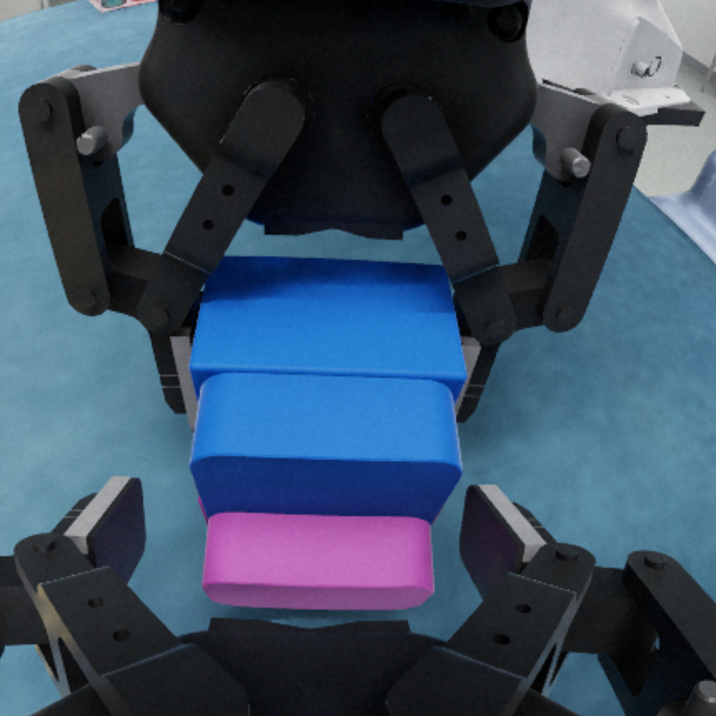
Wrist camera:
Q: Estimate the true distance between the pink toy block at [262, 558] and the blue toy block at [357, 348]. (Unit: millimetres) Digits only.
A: 55
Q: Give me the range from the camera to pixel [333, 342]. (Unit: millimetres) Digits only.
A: 125
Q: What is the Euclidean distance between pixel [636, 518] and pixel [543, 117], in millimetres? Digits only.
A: 160
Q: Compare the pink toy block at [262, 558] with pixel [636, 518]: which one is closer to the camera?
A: pink toy block at [262, 558]
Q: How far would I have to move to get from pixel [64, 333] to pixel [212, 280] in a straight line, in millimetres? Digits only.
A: 129
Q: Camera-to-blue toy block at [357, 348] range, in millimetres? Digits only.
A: 124
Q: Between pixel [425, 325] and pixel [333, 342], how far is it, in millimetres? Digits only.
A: 23
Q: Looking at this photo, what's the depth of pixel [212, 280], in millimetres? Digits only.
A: 133
